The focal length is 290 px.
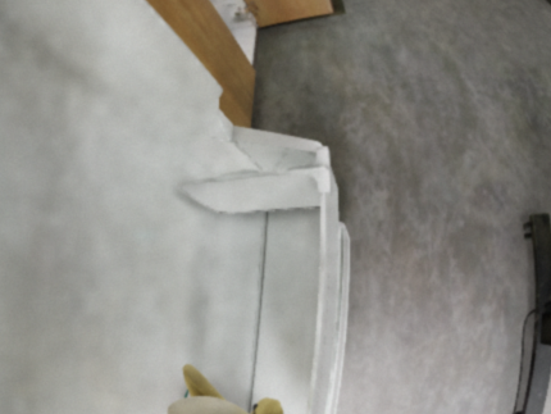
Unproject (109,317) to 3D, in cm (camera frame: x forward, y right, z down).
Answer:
(19.2, -13.1, 8.9)

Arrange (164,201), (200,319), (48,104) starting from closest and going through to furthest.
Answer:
(48,104) → (164,201) → (200,319)

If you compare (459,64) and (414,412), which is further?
(459,64)

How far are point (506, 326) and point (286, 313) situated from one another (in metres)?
0.750

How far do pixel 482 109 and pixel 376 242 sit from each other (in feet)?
2.039

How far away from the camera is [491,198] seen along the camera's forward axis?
714 millimetres

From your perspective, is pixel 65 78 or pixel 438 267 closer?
pixel 65 78

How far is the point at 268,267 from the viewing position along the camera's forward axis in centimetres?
30.7

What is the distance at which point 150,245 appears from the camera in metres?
0.249

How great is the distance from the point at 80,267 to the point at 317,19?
1.412 metres

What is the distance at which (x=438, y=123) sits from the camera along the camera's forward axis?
83.9 centimetres

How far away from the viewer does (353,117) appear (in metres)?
0.949

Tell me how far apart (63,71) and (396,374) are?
89.4 cm

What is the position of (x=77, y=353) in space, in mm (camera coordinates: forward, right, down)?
(157, -142, 109)

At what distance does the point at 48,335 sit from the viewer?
137 mm

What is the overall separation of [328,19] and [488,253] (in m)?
1.154

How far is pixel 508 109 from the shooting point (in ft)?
2.500

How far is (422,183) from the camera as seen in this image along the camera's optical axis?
80.3 cm

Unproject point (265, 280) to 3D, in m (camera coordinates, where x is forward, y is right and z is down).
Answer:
(0.303, -0.009, 0.078)

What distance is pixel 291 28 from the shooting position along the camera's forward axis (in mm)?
1202

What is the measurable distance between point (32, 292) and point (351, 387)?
797 millimetres

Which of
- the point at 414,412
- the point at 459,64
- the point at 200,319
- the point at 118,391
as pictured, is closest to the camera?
the point at 118,391

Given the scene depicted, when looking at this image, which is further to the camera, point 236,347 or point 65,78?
point 236,347
